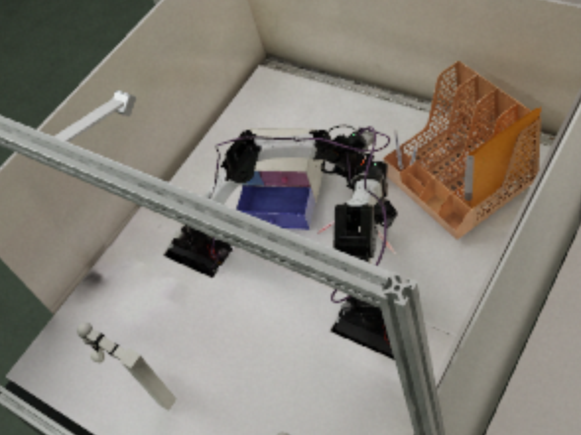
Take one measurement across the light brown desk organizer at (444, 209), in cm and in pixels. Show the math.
Physical size ≈ 41.0 cm
Edges: (427, 212), (509, 94)
Apparent size = sqrt((509 - 427)^2 + (212 - 94)^2) = 144 px
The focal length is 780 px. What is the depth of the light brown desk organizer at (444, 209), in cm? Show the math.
Depth = focal length * physical size / apparent size = 780 * 41.0 / 144 = 222.1 cm
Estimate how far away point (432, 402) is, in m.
1.314
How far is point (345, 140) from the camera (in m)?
2.256
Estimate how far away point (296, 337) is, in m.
2.172
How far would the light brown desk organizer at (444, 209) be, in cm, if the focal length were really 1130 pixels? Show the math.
Depth = focal length * physical size / apparent size = 1130 * 41.0 / 144 = 321.7 cm
